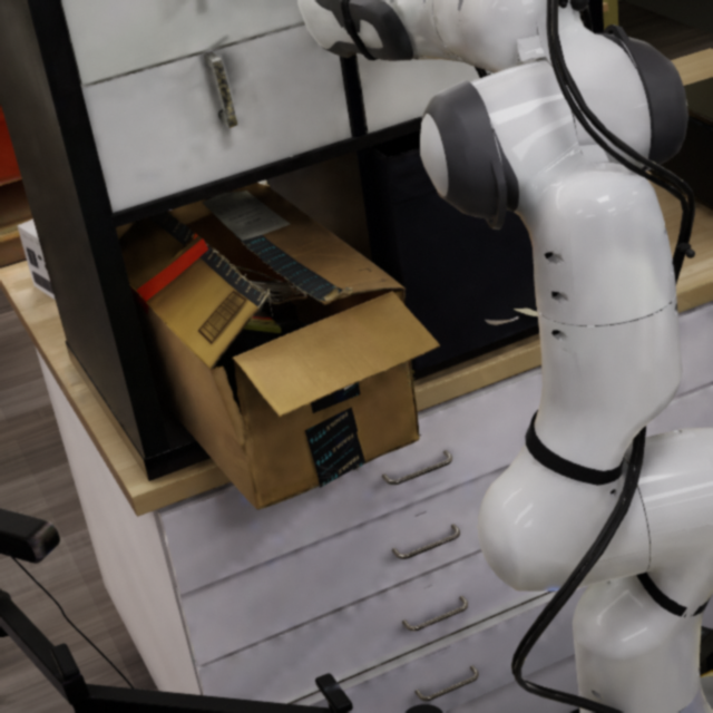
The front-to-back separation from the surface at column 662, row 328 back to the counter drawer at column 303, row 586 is 102 centimetres.
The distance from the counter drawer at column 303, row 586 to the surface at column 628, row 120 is 117 centimetres.
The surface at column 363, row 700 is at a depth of 227 centimetres.
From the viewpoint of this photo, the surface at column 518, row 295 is 206 centimetres away.
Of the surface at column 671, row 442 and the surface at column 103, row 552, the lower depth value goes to the surface at column 671, row 442.
